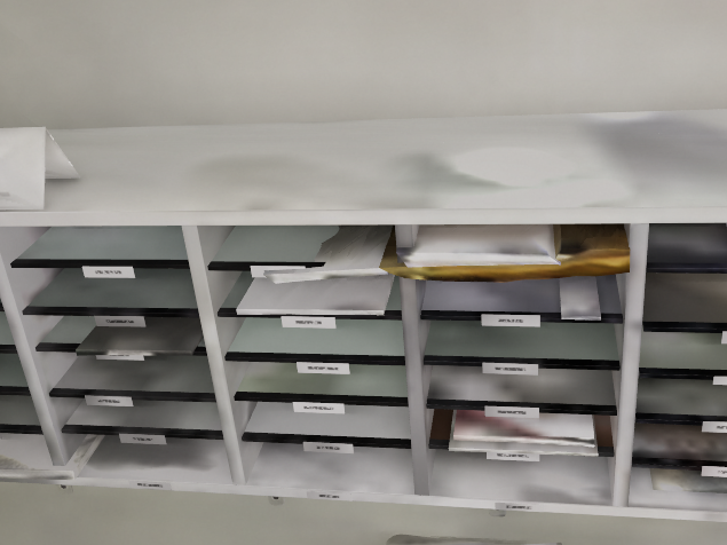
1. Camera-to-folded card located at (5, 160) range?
41.4 in
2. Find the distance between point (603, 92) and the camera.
46.0 in
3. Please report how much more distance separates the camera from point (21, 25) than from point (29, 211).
8.6 in
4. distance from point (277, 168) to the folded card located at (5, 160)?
12.6 in
